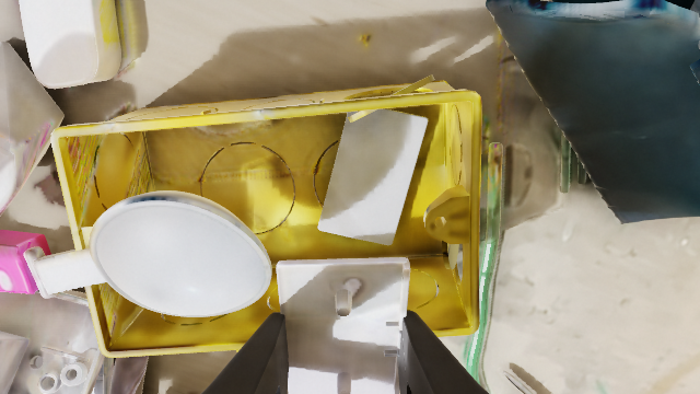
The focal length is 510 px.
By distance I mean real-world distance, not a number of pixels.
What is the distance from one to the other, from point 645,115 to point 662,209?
0.045m

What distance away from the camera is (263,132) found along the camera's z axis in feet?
0.539

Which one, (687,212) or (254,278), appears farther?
(687,212)

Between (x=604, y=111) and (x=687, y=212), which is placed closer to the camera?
(x=604, y=111)

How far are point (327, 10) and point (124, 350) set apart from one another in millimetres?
114

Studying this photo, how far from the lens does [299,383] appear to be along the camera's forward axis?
0.379 feet

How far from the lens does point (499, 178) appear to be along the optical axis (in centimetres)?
16.6

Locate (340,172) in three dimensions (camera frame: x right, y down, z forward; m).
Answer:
(-0.003, -0.008, 0.160)

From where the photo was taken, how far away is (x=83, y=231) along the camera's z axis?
0.421ft

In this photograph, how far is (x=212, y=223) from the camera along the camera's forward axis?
111mm

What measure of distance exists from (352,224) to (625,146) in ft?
0.269

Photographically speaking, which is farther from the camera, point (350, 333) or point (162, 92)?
point (162, 92)

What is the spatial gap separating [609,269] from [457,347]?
60 mm

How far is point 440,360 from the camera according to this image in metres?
0.082

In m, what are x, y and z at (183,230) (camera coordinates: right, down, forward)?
(-0.036, 0.007, 0.110)

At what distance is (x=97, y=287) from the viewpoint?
134mm

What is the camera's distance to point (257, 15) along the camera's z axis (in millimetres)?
157
